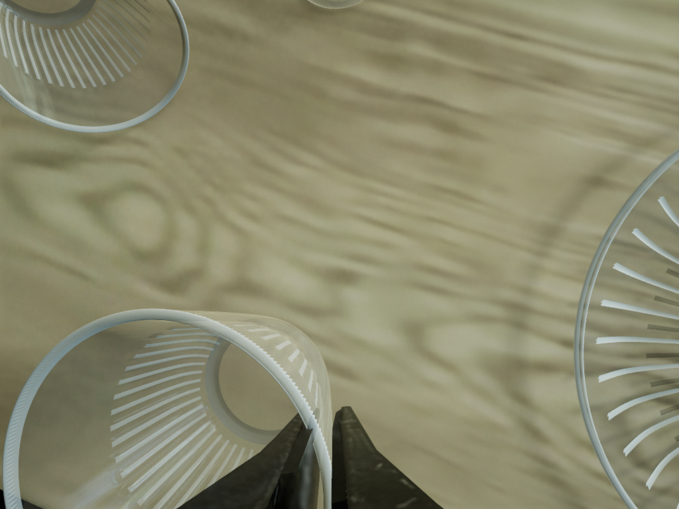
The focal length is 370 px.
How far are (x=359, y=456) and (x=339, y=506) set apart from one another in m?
0.016

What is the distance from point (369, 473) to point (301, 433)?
0.027 meters

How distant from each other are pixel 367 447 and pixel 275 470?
0.019 m

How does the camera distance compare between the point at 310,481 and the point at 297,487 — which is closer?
the point at 297,487

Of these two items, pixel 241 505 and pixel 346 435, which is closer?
pixel 241 505

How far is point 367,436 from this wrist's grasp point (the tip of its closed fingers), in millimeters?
31

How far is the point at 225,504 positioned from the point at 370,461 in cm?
2.6

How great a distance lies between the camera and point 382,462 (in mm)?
65

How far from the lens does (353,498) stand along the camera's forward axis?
52mm

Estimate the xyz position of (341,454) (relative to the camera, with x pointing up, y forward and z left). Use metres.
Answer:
(-0.038, 0.069, 0.000)

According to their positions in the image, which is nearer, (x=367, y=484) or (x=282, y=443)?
(x=367, y=484)

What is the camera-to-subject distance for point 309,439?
0.250 ft

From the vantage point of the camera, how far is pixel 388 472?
2.40 inches

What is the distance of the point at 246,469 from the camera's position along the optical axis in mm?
64

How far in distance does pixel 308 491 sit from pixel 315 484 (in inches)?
0.74

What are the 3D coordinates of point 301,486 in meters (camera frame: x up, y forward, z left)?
(-0.041, 0.066, 0.007)

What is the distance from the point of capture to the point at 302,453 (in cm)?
6.7

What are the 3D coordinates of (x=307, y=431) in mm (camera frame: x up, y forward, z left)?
(-40, 82, 7)

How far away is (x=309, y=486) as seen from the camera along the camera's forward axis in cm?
8.1

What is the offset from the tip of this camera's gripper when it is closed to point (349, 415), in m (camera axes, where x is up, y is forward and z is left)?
(0.001, -0.011, -0.007)

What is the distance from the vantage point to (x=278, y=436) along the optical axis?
0.082 m

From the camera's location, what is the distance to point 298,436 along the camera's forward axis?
8.2 cm
